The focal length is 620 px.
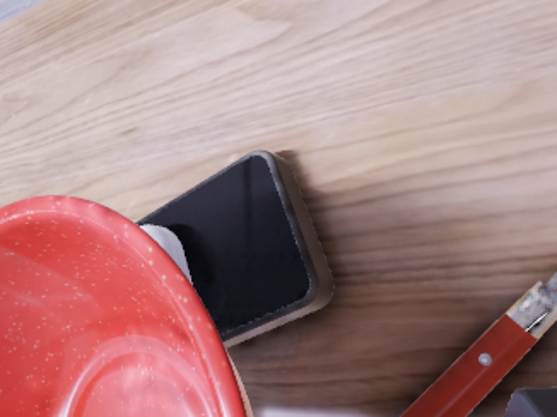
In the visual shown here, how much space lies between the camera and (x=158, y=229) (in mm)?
299

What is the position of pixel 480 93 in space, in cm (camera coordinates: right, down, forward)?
(8.2, -4.8, 27.1)

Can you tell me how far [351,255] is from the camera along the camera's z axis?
288 mm

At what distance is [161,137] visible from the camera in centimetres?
36.0

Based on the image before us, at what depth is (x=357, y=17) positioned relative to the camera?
30.6 cm

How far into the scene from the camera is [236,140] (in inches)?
13.04

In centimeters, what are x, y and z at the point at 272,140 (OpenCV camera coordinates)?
(-0.4, -3.4, 32.0)

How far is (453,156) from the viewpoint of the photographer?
10.74 inches

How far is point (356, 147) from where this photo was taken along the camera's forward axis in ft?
0.970

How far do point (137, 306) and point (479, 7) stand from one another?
0.622ft

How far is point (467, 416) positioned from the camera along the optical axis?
25.4 cm

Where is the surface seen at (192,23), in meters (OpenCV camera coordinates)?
(-0.051, -0.109, 0.362)

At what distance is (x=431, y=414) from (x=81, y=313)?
0.138 m

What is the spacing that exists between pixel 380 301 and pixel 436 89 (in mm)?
94

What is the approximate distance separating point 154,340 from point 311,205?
4.58 inches

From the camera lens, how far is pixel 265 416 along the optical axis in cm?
29.6
